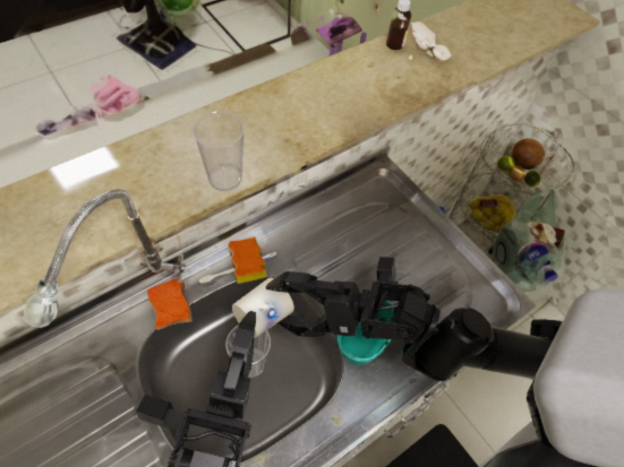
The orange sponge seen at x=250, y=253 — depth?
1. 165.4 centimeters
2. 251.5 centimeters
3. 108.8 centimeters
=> 3. 108.8 centimeters
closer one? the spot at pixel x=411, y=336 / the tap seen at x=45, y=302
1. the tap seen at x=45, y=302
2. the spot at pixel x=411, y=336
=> 1. the tap seen at x=45, y=302
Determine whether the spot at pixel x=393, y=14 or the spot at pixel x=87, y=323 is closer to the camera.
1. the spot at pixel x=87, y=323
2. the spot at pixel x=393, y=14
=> 1. the spot at pixel x=87, y=323
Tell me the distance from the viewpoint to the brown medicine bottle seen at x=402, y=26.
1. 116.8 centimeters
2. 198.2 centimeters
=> 1. 116.8 centimeters
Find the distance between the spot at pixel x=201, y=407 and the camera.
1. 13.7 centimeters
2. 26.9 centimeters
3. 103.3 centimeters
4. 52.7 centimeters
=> 3. 103.3 centimeters
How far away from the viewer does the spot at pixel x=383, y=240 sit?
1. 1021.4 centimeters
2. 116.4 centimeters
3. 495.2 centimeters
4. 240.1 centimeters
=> 2. 116.4 centimeters
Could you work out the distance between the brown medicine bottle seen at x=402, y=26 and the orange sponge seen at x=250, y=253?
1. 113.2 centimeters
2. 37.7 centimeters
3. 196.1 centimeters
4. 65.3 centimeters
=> 4. 65.3 centimeters
